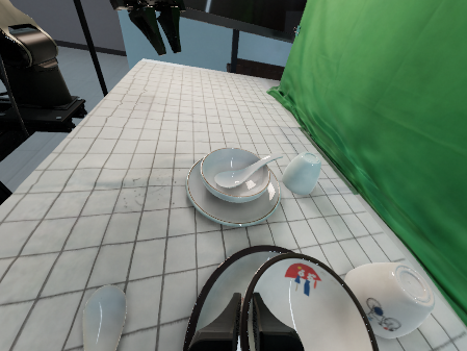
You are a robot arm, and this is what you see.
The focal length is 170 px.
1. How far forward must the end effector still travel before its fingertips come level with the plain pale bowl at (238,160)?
Roughly 0.187m ahead of the tips.
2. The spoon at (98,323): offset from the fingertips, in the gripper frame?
The gripper should go 0.145m to the left, 0.026m down and 0.017m forward.
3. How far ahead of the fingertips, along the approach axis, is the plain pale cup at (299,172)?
0.170m.
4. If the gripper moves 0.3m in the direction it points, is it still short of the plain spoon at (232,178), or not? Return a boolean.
False
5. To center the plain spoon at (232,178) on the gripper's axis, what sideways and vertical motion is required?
To center the plain spoon at (232,178) on the tool axis, the gripper moves 0.028m to the left and 0.119m up.
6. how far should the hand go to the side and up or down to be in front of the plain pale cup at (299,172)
Adjust 0.103m to the right and 0.131m up.
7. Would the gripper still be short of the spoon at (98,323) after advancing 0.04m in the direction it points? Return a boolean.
False
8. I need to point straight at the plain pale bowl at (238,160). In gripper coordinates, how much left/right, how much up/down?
Shift 0.018m to the left and 0.156m up.
